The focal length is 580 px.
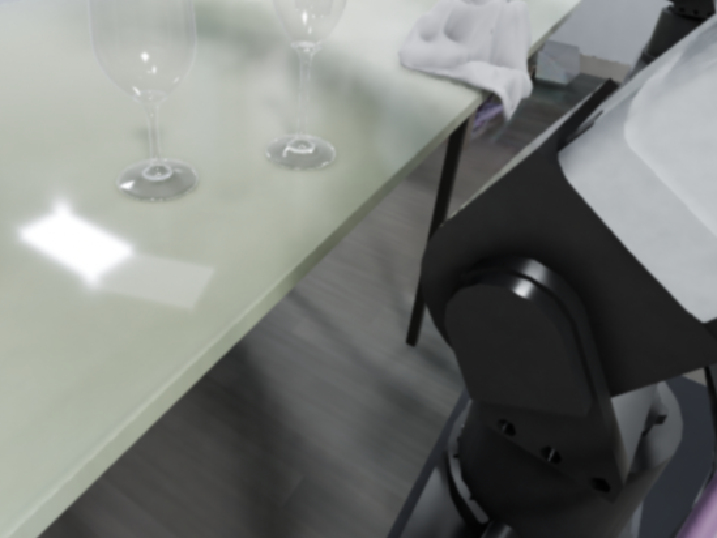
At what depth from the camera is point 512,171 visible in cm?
14.2

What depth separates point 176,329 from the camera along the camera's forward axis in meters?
0.295

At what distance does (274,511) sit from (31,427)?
0.830 metres

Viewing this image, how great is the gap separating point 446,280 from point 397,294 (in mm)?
1272

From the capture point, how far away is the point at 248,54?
0.602 metres

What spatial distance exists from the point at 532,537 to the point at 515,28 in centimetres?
53.2

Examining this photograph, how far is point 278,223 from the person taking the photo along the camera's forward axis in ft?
1.219

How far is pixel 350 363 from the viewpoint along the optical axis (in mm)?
1261

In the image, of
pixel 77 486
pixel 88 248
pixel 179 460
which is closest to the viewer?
pixel 77 486

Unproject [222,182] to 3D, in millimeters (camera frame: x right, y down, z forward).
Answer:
(-98, -64, 402)

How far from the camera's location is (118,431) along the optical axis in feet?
0.818

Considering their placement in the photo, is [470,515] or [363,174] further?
[363,174]

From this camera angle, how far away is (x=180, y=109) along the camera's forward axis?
1.586ft

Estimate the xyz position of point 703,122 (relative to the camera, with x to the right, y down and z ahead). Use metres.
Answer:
(0.069, -0.030, 0.117)

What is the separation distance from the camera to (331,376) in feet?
4.033

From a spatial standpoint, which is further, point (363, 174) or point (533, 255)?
point (363, 174)

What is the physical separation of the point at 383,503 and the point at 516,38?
2.577 ft
